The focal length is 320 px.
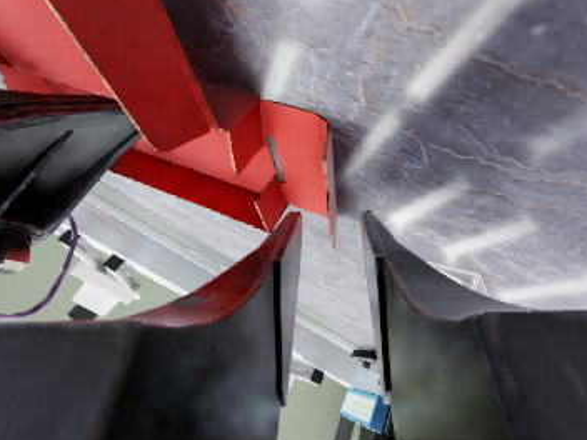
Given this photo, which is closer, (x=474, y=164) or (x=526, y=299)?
(x=474, y=164)

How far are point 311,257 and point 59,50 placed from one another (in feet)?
0.618

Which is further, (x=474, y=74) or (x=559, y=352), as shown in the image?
(x=474, y=74)

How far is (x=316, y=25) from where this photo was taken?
0.093m

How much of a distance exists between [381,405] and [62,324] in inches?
34.74

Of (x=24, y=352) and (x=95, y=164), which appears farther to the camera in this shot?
(x=95, y=164)

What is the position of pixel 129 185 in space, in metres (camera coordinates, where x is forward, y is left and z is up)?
(0.328, 0.148, 0.037)

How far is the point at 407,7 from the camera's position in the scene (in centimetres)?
7.5

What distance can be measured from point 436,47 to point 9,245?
19.9 cm

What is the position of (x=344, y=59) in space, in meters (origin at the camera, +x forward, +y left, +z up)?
(0.097, -0.017, 0.053)

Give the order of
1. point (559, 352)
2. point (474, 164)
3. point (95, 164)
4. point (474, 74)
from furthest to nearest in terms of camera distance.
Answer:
point (95, 164)
point (474, 164)
point (474, 74)
point (559, 352)

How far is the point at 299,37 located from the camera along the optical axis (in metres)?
0.099

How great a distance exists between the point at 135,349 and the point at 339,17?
9.3 cm

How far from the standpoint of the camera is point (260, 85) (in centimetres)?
12.7

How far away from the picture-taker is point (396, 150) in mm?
119

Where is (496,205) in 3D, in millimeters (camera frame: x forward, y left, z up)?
(116, -81, 6)

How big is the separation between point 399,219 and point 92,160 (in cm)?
16.2

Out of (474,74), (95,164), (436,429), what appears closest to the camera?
(436,429)

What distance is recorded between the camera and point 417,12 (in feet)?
0.244

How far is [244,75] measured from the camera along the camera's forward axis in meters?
0.127

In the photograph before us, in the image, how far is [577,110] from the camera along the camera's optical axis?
73mm

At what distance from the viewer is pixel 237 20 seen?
10.7 centimetres

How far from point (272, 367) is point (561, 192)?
0.108 meters
